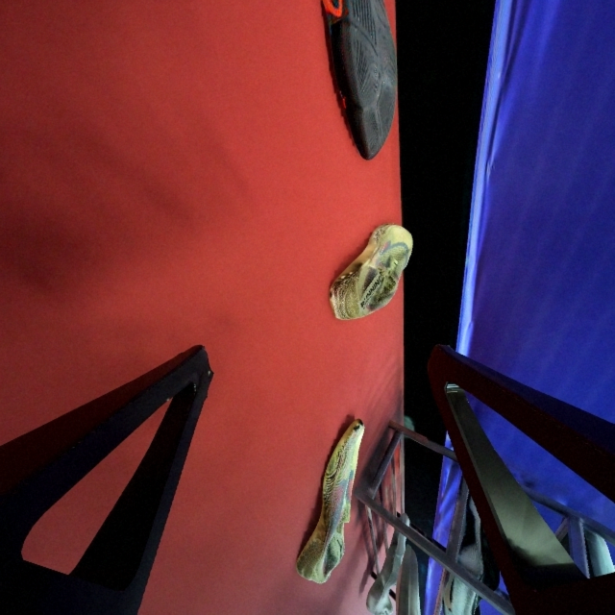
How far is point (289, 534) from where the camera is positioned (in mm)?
339

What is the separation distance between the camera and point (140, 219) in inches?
5.71

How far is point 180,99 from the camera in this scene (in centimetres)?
15.1

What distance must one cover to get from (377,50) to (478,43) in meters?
0.170

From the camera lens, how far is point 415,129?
1.271ft

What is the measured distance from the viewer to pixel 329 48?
245 millimetres

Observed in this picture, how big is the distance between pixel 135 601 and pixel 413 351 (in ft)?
2.187

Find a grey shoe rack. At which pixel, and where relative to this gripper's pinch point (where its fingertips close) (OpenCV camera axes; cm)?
(444, 558), offset (24.3, 43.5, 30.7)

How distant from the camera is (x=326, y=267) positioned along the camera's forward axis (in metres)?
0.303

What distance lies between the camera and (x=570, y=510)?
0.417m

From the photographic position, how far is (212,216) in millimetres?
179

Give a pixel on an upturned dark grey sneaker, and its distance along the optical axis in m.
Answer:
(367,112), 0.278 m

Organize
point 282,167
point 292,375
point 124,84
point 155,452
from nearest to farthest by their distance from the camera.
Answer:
1. point 155,452
2. point 124,84
3. point 282,167
4. point 292,375

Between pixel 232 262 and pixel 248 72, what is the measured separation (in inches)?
6.18

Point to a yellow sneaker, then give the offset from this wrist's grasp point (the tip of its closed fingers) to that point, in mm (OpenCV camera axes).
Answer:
(351,291), offset (55, -42, 209)

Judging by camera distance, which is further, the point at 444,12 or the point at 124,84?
the point at 444,12

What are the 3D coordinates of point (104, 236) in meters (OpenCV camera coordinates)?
(-0.123, -0.043, 0.133)

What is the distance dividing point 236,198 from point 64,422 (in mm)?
190

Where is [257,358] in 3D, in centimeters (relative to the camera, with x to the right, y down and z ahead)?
(-5.4, 5.5, 23.7)

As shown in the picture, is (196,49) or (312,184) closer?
(196,49)
